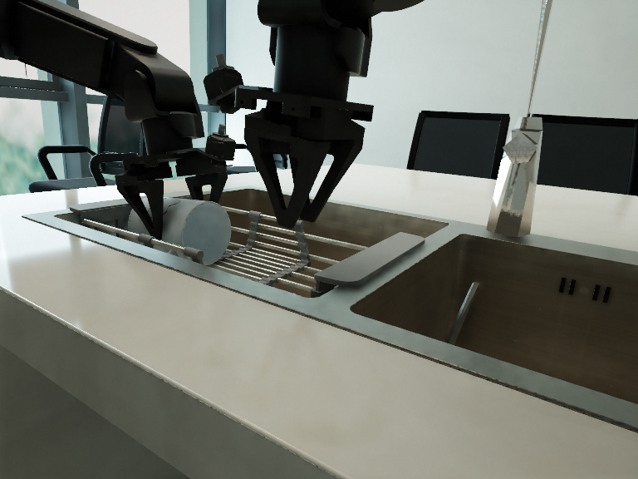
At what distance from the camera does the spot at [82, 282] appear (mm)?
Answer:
327 mm
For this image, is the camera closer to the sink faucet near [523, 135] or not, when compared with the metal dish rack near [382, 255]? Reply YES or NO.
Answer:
NO
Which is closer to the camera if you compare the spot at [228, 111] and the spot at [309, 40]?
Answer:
the spot at [309, 40]
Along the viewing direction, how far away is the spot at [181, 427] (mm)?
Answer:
216 mm
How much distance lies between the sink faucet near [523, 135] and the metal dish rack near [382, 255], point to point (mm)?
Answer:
245 mm
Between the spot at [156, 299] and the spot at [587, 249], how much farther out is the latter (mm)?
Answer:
207 mm
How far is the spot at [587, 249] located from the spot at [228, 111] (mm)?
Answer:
444 mm
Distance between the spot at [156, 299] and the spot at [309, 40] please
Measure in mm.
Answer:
210 mm
